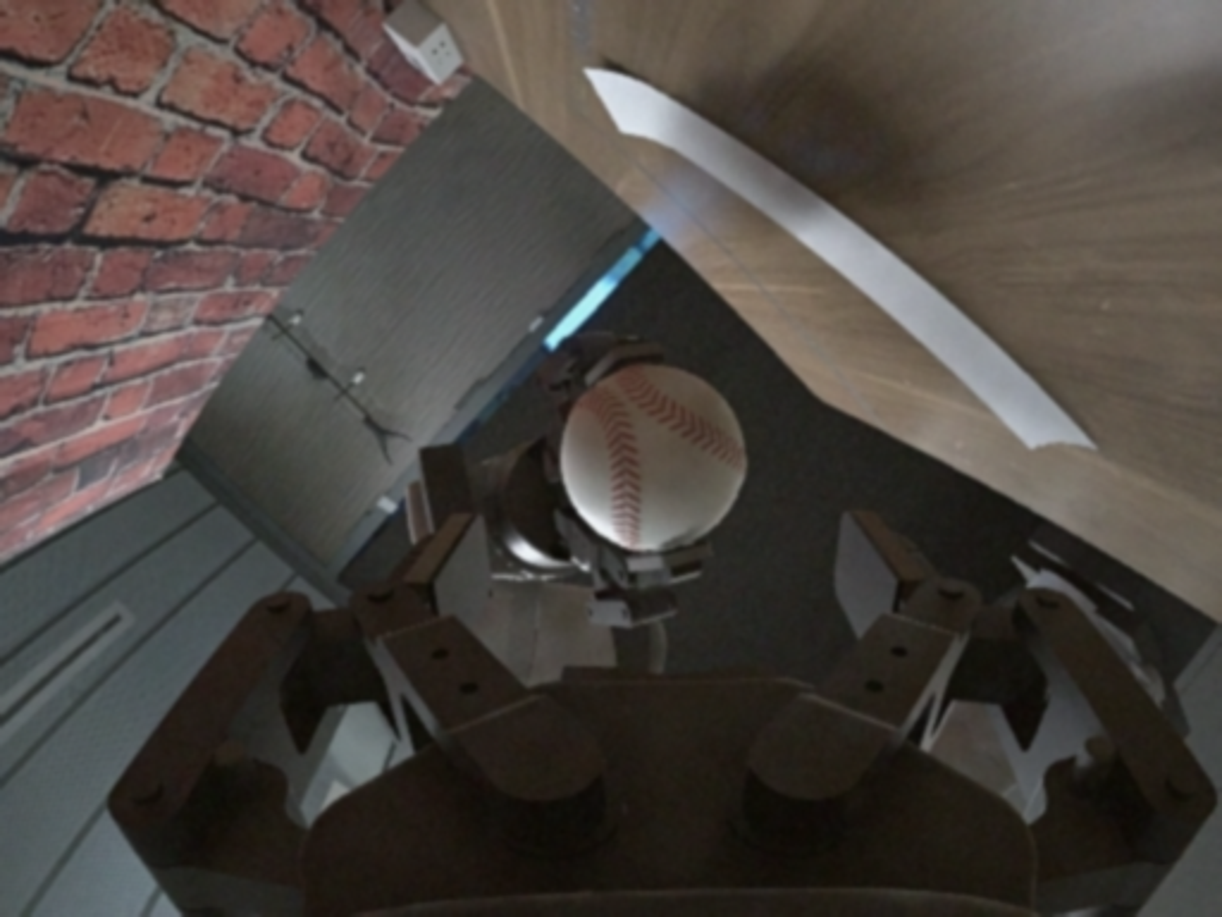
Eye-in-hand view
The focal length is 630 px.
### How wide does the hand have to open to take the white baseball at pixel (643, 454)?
7.0 centimetres.

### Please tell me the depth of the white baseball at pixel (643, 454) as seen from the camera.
21.7 centimetres.

